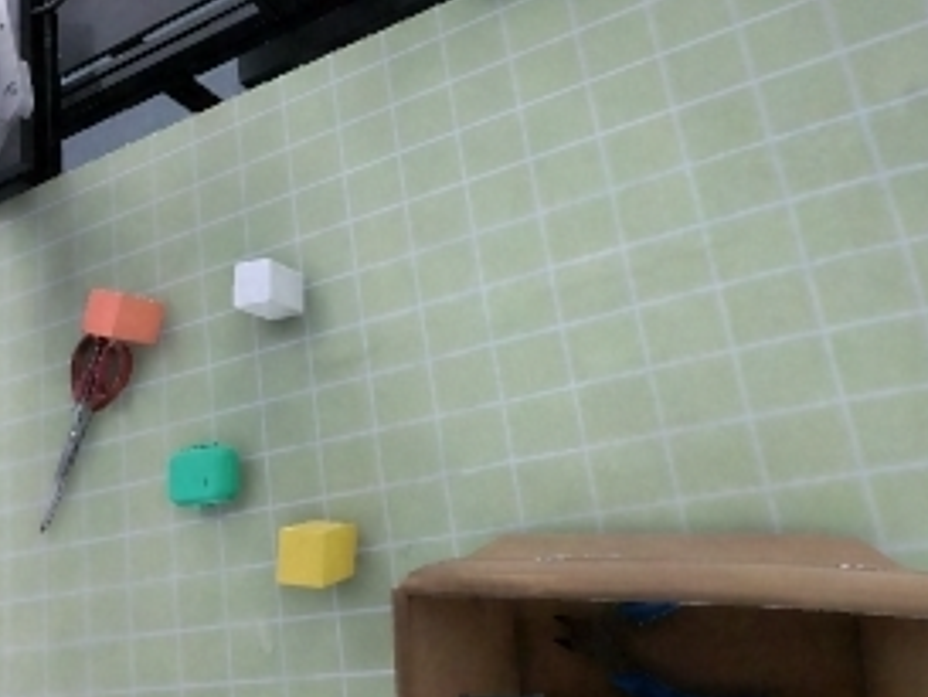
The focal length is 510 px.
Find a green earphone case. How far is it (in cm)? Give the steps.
Location: (212, 481)
Endpoints: (167, 476), (237, 476)
Apparent size = 237 − 167 = 70 px
True size ≈ 5.4 cm
Distance from the camera = focal length × true size / apparent size = 510 × 5.4 / 70 = 39.3 cm
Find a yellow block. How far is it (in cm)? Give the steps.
Location: (331, 559)
Endpoints: (314, 587), (319, 520)
Apparent size = √((319 − 314)² + (587 − 520)²) = 67 px
True size ≈ 4.0 cm
Distance from the camera = focal length × true size / apparent size = 510 × 4.0 / 67 = 30.4 cm
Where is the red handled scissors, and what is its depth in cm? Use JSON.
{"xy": [73, 443], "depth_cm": 43.1}
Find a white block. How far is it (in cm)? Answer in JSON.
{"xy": [280, 283], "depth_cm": 36.5}
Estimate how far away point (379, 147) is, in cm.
38.1
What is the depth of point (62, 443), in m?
0.44
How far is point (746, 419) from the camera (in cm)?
28.7
